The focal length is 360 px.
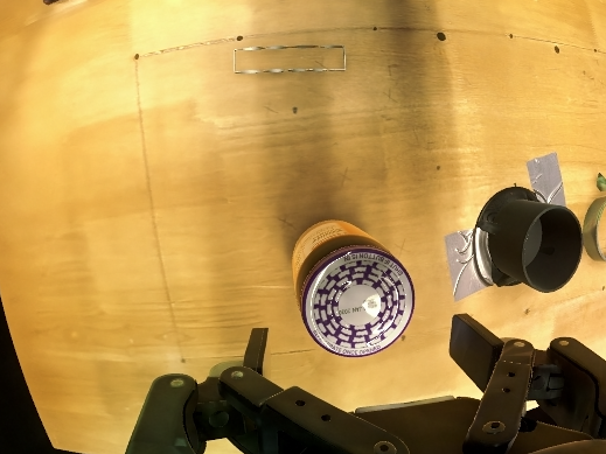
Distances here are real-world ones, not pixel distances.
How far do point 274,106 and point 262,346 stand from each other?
0.23 m

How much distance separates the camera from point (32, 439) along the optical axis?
33.2cm

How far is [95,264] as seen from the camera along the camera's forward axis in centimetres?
31.8

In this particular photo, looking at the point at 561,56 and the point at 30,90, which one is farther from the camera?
the point at 561,56

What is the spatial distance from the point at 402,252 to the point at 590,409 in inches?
10.22

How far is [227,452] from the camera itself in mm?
352

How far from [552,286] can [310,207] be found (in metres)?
0.24

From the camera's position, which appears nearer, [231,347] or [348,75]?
[348,75]

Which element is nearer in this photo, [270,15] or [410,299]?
[410,299]

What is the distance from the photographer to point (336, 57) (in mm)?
306

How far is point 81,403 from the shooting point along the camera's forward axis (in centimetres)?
33.7

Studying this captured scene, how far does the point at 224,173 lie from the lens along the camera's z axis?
12.38 inches

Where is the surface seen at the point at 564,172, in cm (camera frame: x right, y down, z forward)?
(29.5, -6.0, 33.1)

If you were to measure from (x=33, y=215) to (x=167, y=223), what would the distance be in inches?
6.30

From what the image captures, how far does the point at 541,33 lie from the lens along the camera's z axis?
0.31m

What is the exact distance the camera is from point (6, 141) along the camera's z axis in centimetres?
29.6

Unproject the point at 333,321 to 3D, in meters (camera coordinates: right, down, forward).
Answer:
(0.018, 0.054, 0.201)
